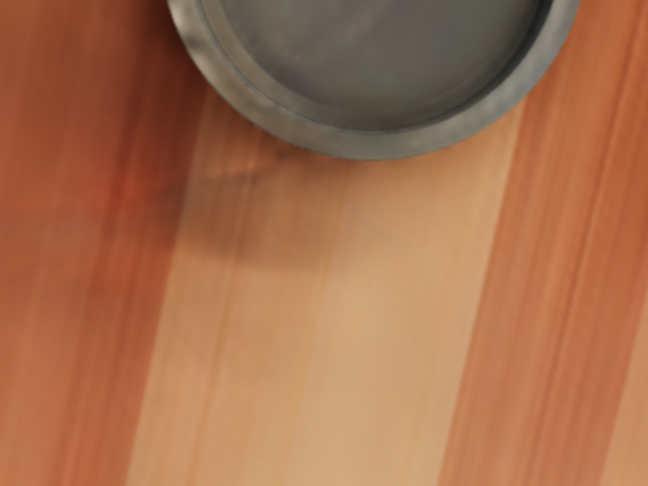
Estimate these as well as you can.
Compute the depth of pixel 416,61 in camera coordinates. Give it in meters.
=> Pixel 416,61 sits about 0.184 m away.
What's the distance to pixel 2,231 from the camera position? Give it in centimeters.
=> Maybe 20.9 cm.
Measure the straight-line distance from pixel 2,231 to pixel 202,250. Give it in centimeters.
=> 3.8 cm or so.
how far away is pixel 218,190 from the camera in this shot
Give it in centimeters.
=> Approximately 21.0 cm.
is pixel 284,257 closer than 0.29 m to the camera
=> Yep
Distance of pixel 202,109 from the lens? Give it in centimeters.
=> It's about 20.8 cm away.
